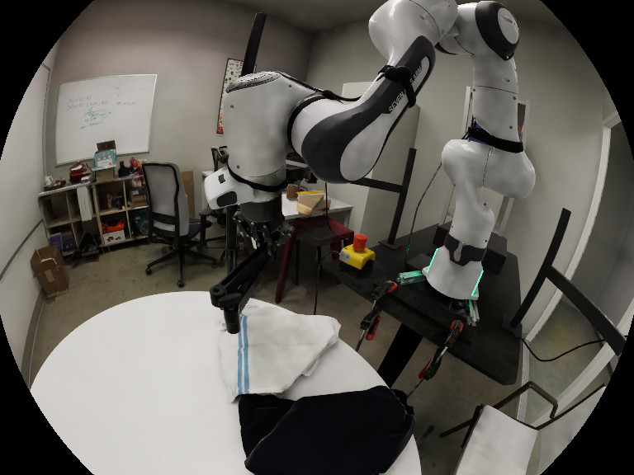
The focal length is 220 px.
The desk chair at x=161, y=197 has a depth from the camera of 146 cm.
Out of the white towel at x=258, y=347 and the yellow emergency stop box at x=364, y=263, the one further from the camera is the yellow emergency stop box.
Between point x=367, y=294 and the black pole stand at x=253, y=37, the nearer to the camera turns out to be the black pole stand at x=253, y=37.
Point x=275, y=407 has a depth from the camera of 34 cm.
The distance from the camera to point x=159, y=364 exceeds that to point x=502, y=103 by 8 cm.
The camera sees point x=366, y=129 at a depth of 22 cm.
